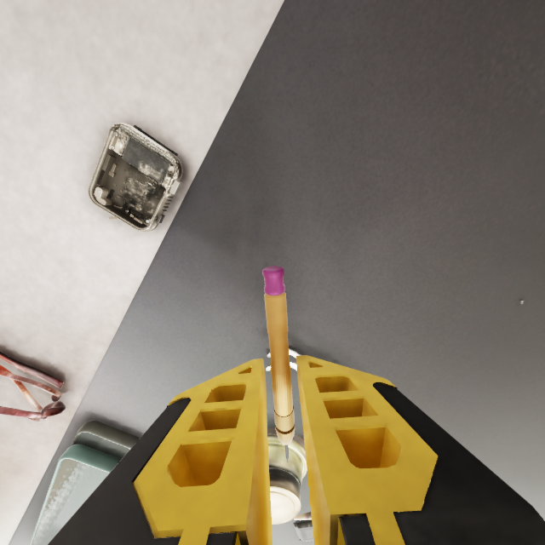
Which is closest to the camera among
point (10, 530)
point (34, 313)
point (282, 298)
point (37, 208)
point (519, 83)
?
point (282, 298)

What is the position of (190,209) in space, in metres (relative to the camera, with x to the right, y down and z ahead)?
(-0.045, -0.034, 0.117)

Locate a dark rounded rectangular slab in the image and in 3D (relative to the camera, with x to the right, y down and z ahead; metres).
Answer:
(111, 439), at (-0.118, 0.123, 0.158)

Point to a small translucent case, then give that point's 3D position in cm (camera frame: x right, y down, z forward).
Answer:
(142,178), at (-6.8, -4.9, 11.3)

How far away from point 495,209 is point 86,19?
0.711 feet

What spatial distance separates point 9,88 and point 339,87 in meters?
0.160

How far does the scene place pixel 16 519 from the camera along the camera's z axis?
212 millimetres

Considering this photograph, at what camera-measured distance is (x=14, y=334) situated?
14.8cm

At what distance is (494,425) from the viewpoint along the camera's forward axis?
155mm

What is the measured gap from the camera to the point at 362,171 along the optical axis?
0.109 m

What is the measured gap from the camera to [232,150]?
10.8cm

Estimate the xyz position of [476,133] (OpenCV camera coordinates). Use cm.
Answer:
(9.7, -6.6, 10.3)

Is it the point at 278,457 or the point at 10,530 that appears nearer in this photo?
the point at 278,457

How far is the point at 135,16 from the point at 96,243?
111 mm

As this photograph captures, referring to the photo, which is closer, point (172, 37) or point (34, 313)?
point (172, 37)

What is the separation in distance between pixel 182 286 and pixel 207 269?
0.019 metres

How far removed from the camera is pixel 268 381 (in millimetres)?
149

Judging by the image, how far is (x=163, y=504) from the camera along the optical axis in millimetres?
32

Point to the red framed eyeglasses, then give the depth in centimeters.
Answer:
[44,414], 14.0 centimeters

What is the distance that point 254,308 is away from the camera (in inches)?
5.24
